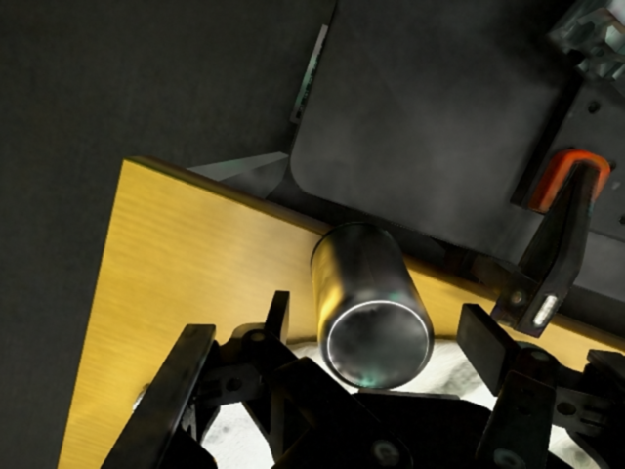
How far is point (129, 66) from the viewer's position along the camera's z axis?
2.869 feet

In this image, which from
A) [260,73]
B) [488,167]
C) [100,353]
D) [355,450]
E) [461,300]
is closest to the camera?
[355,450]

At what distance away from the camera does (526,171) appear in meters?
0.20

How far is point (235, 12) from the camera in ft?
2.72

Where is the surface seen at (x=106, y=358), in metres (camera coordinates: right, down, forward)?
(-0.162, 0.097, 0.254)

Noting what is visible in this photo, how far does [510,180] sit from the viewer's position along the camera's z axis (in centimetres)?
20.4

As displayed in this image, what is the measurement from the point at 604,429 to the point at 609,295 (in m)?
0.16

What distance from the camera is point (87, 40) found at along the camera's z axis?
0.86m

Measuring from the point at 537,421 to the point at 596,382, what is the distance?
0.04m

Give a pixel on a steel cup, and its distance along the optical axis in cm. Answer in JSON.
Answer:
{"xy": [365, 263], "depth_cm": 15.8}

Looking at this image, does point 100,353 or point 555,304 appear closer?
point 555,304

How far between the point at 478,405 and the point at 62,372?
1.50 m

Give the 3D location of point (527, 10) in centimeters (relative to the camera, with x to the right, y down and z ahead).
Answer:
(12.0, -12.5, 17.9)

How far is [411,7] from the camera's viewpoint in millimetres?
181

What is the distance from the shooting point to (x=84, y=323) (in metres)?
1.10

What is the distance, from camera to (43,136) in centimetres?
93.3

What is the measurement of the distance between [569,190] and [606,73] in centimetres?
6.0

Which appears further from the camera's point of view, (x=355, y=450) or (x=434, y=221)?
(x=434, y=221)
